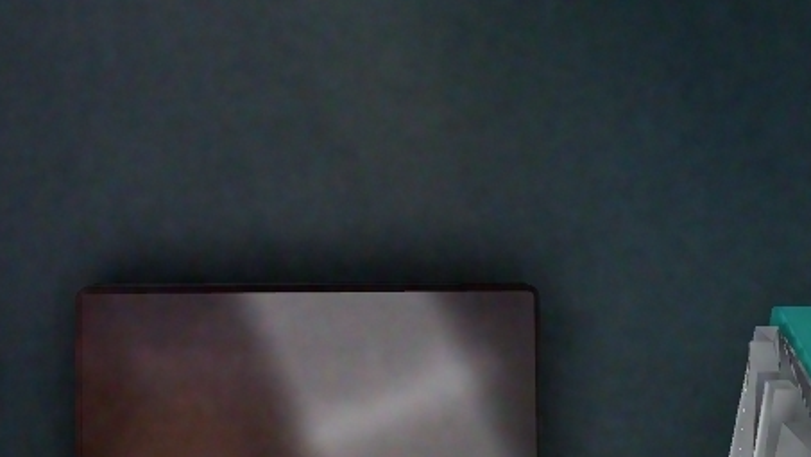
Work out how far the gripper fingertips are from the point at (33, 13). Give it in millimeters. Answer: 67
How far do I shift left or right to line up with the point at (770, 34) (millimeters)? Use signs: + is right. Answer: 53
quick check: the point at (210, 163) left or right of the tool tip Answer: left
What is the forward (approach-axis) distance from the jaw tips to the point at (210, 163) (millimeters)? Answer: 42
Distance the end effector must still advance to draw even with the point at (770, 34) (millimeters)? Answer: 50
